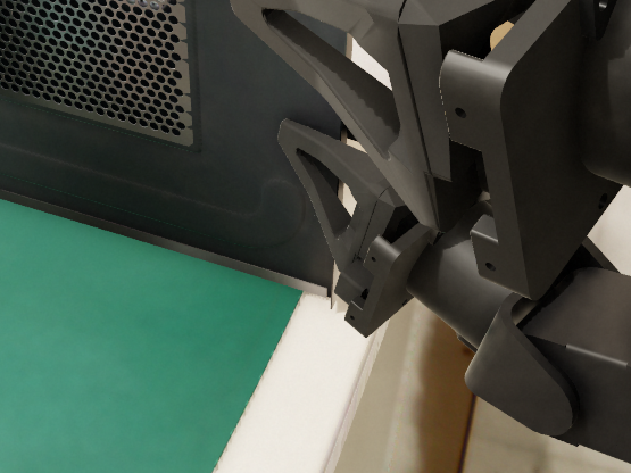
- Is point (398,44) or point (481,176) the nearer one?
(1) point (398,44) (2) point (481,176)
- 1
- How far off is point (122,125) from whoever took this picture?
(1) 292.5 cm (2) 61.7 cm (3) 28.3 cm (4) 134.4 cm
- 2
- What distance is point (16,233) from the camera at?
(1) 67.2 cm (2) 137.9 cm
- 1
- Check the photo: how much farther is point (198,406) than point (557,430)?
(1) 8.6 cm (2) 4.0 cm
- 1
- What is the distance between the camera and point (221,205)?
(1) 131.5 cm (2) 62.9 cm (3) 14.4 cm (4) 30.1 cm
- 2
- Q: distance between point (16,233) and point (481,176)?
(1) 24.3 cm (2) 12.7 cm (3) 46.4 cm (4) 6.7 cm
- 3
